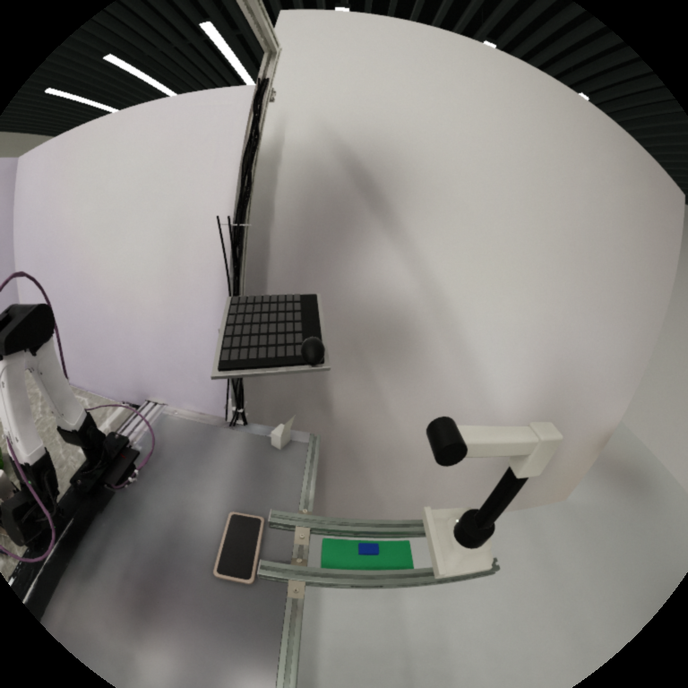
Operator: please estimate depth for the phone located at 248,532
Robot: 43.5 cm.
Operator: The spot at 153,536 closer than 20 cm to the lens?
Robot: No.
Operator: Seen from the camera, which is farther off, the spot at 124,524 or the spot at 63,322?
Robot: The spot at 63,322.
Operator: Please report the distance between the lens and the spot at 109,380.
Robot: 73.3 cm.
